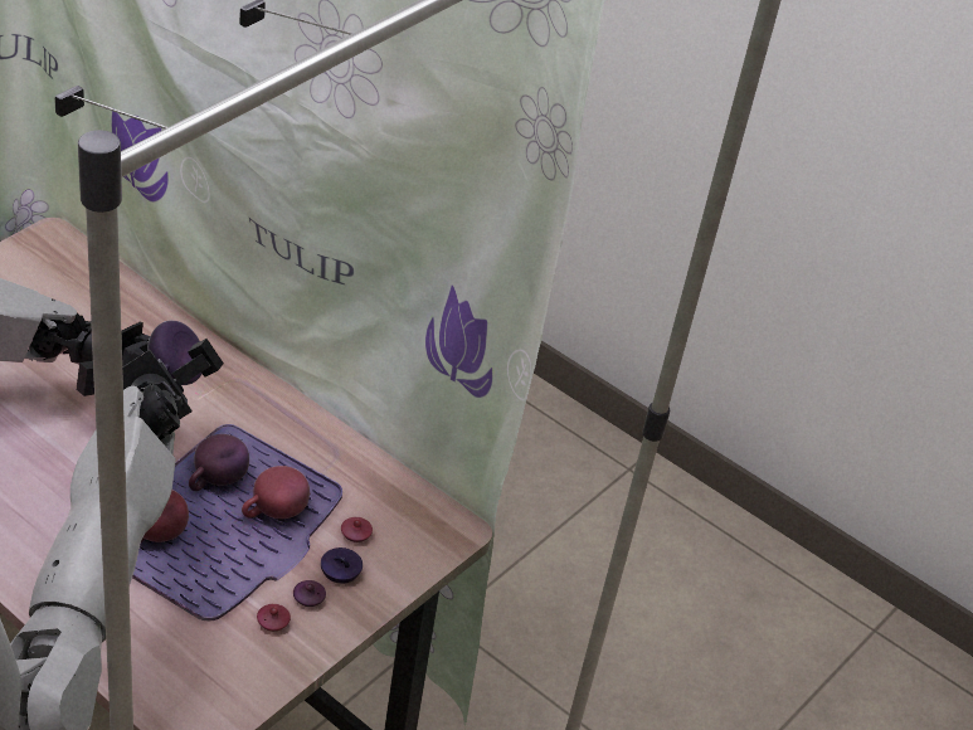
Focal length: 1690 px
To grasp the red teapot at column 272, row 488, what opening width is needed, in meters?
Answer:
0.08 m.
Am I right that the dark brown teapot at column 218, row 449 is wider than 0.1 m?
Answer:
No.
Work out how far the dark brown teapot at column 218, row 449 is from the red teapot at column 272, row 488. Give it in meters.
Answer:
0.11 m.
